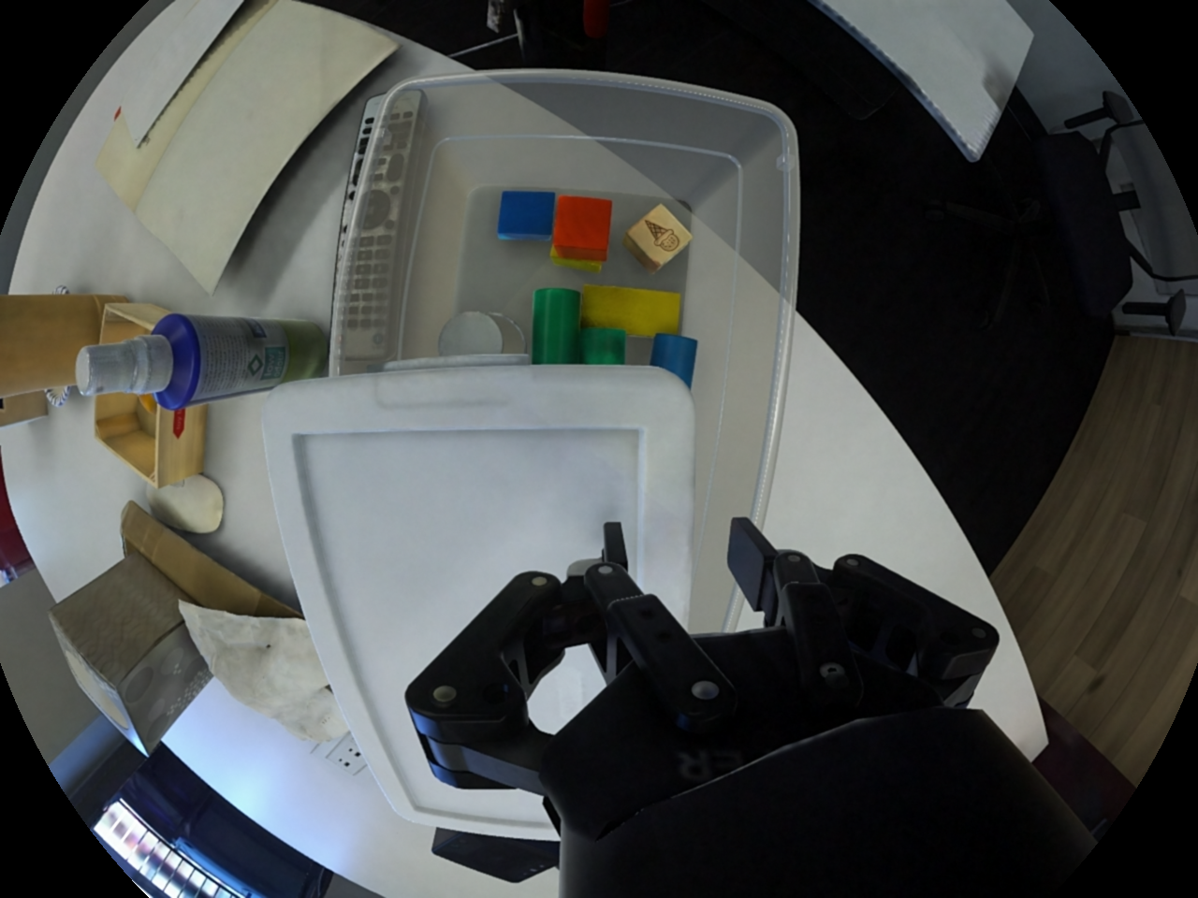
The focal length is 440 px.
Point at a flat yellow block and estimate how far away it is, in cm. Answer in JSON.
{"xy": [648, 310], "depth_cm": 25.9}
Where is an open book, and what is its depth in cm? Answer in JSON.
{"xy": [235, 152], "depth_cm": 19.8}
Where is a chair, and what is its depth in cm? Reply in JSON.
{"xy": [1013, 228], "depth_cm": 80.4}
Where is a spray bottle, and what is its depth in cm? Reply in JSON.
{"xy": [236, 351], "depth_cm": 17.7}
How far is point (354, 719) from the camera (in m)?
0.208
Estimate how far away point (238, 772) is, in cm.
39.1
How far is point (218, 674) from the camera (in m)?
0.230
